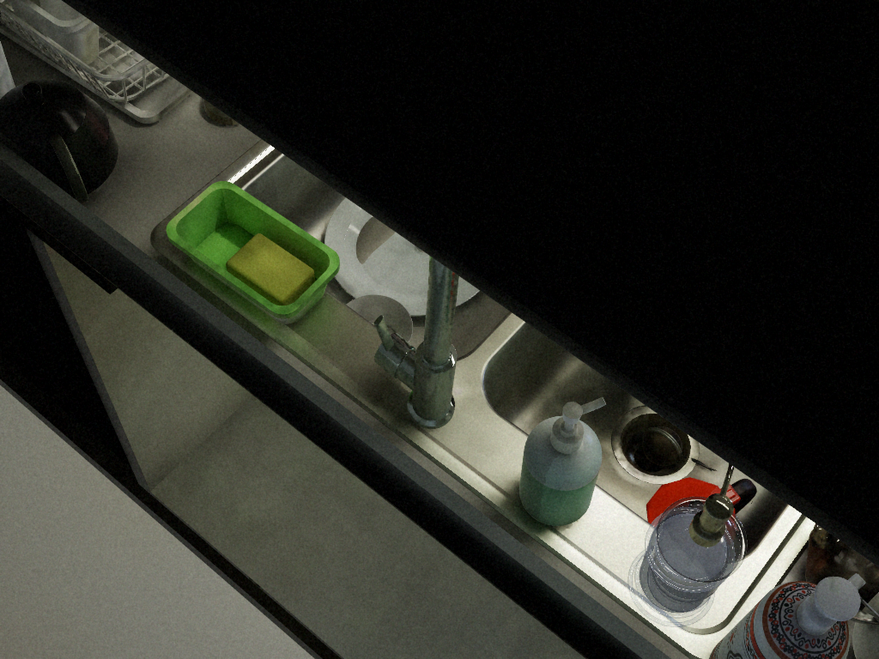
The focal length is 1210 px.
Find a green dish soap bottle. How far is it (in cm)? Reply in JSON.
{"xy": [560, 483], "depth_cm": 121.0}
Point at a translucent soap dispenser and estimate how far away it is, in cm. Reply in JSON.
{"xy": [702, 525], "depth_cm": 113.2}
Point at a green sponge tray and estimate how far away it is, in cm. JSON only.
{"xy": [216, 234], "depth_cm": 149.3}
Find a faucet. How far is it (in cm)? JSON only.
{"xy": [435, 373], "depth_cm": 127.8}
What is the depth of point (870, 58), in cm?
50.0
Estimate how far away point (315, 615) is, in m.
2.066
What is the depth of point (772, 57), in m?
0.534
